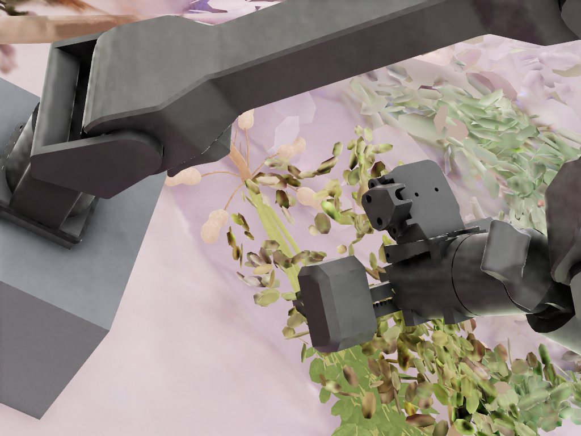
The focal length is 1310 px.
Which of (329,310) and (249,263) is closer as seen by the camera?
(329,310)

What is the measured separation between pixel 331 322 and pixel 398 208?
0.298 ft

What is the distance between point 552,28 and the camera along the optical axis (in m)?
0.631

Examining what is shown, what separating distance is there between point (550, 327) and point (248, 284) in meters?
0.247

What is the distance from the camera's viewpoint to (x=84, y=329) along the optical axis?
0.797 m

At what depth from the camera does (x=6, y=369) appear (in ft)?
2.803

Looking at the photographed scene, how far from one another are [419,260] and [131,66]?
0.290m

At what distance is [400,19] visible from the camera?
65.0 cm

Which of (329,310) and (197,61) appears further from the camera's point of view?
(329,310)

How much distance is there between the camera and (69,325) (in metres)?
0.797

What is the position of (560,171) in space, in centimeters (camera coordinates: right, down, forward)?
(17.1, -3.0, 82.8)

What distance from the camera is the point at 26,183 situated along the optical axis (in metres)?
0.763

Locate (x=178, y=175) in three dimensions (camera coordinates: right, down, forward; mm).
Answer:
(-89, -34, 1039)

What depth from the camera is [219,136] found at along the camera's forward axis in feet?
2.386

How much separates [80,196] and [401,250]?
24.9cm

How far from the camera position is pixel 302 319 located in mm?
985

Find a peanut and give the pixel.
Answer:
(215, 221)

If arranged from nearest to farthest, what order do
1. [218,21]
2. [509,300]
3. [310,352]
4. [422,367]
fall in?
[509,300], [422,367], [310,352], [218,21]
